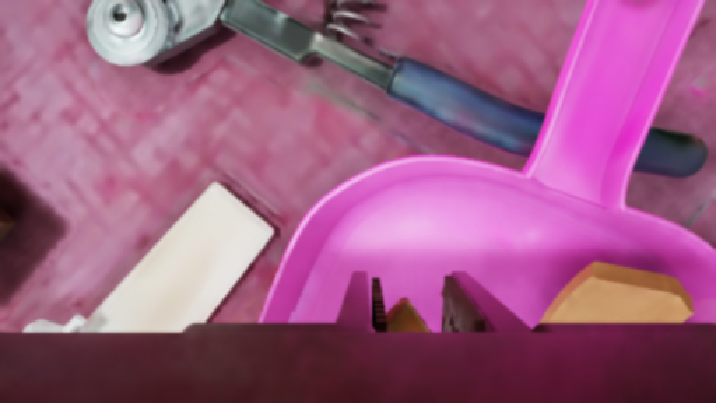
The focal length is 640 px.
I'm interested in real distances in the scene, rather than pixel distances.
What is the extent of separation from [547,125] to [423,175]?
0.132ft

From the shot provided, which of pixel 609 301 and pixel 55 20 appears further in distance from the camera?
pixel 55 20

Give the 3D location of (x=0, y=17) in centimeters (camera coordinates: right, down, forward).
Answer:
(-10.4, -5.4, 18.7)

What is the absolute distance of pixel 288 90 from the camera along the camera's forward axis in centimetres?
18.7

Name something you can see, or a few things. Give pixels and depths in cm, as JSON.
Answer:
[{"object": "blue-handled wheeled nippers", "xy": [147, 21], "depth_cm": 16.8}]

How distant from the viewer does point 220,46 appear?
0.613 feet

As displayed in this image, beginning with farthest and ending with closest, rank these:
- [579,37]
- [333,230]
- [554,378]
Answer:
[333,230]
[579,37]
[554,378]

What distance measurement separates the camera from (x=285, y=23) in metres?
0.176

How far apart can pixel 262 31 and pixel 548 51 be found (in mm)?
83

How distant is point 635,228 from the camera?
172mm

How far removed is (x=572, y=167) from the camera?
0.164 meters

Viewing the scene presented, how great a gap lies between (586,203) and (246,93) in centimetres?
9.9

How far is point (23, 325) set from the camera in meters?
0.190

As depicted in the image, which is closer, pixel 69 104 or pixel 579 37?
pixel 579 37

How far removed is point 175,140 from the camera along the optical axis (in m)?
0.188

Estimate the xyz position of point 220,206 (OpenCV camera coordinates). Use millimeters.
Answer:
(-40, 1, 184)

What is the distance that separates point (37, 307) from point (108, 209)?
0.036 meters

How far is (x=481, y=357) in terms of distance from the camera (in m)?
0.065
